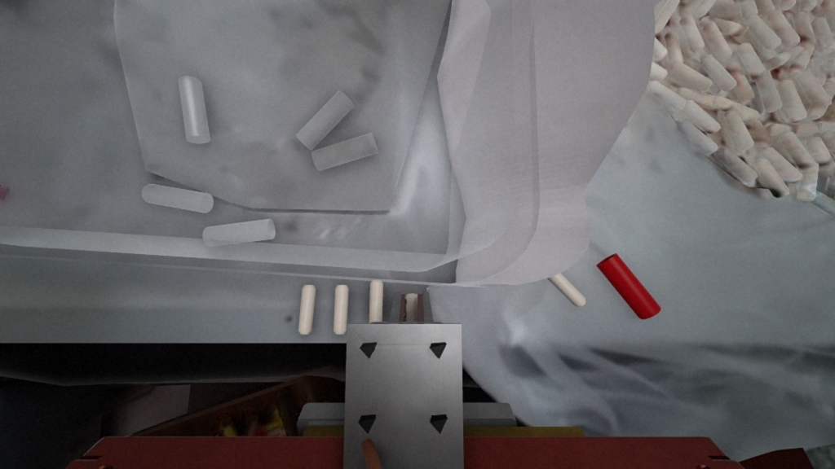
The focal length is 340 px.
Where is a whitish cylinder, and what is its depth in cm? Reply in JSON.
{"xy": [767, 85], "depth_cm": 25.2}
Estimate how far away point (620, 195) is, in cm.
25.4
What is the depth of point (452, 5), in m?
0.296
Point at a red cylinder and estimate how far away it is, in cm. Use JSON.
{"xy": [625, 283], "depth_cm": 22.2}
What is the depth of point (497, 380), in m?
0.214
